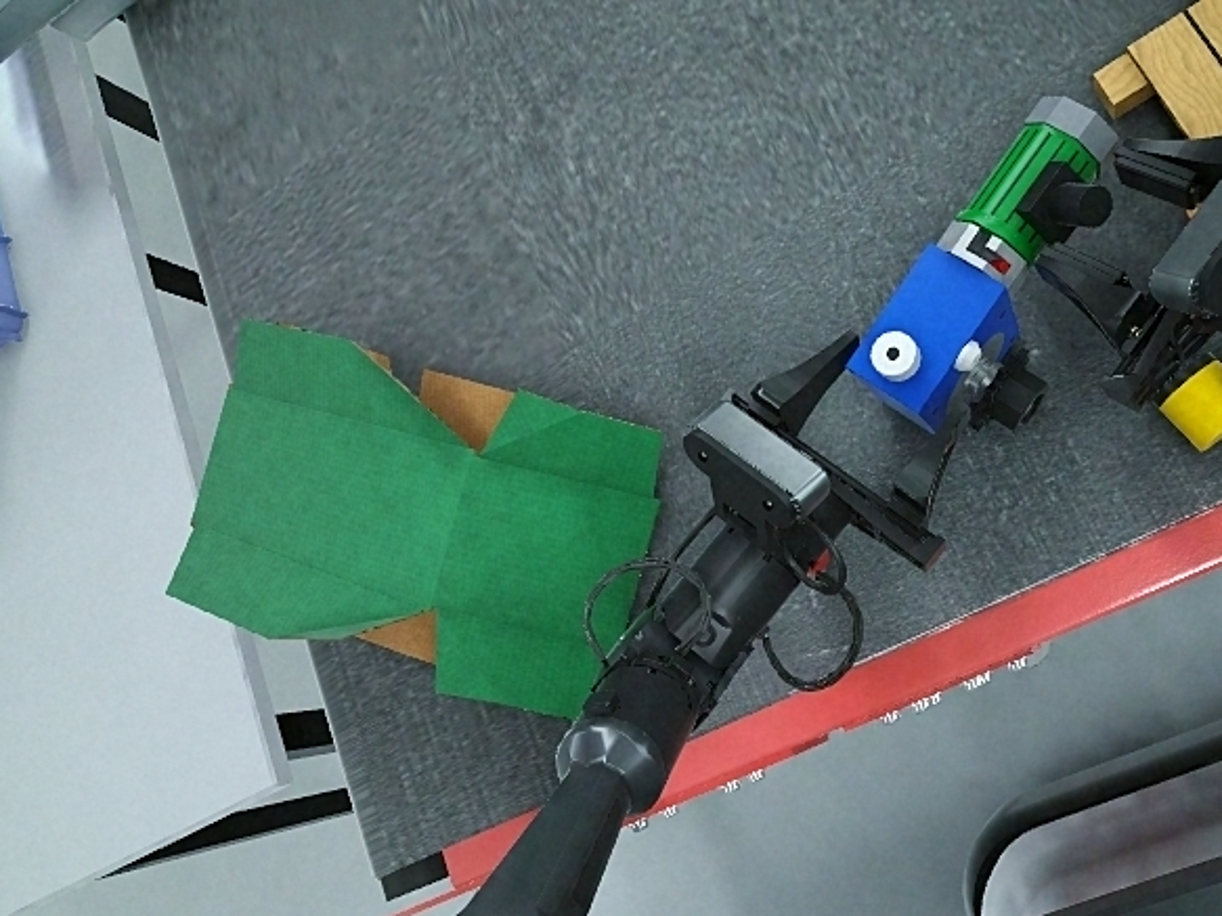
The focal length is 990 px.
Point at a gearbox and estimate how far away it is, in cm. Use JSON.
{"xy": [950, 288], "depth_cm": 58.0}
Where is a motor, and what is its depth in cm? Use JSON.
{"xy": [1049, 149], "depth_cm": 56.7}
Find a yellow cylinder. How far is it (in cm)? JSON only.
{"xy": [1202, 420], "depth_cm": 57.9}
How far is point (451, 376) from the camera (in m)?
0.79
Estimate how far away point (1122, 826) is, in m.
1.03
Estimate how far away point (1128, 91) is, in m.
0.63
